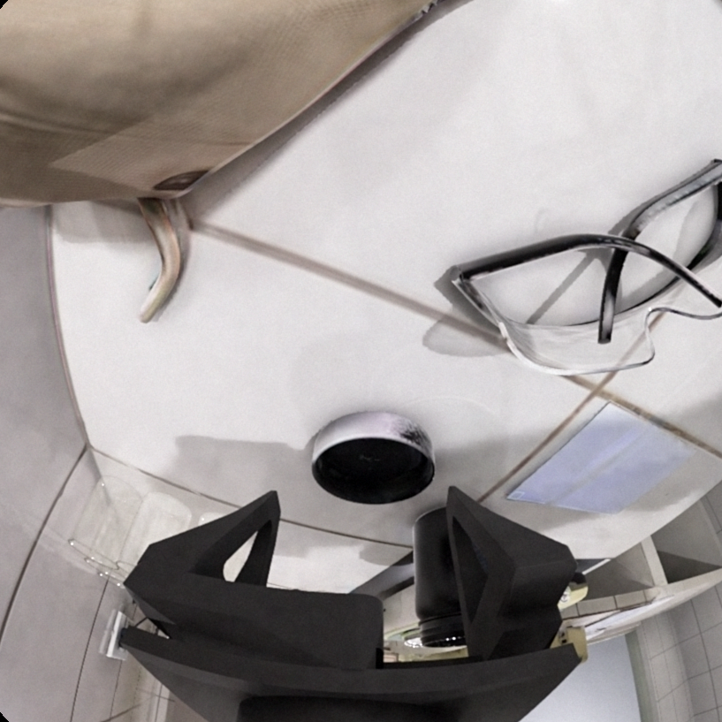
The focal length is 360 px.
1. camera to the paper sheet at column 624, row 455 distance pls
0.191 m
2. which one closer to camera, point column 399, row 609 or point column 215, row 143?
point column 215, row 143
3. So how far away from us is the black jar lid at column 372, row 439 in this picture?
0.183 m
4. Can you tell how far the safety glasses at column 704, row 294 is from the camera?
0.082 m
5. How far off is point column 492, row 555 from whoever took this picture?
0.089 m
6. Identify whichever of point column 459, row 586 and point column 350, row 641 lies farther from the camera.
point column 459, row 586
